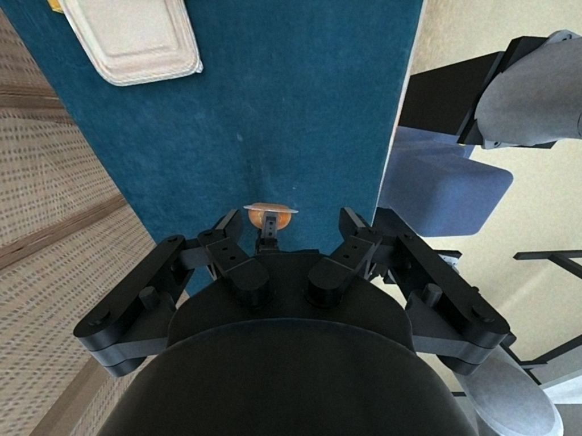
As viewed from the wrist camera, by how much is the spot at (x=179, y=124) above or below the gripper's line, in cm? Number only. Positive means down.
-9.0

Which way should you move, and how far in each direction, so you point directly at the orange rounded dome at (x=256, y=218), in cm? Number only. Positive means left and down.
(5.3, 4.9)

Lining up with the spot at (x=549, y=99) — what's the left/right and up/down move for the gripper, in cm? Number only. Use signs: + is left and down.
(-39.0, -11.5)

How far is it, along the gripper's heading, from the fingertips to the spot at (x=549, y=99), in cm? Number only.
17.0

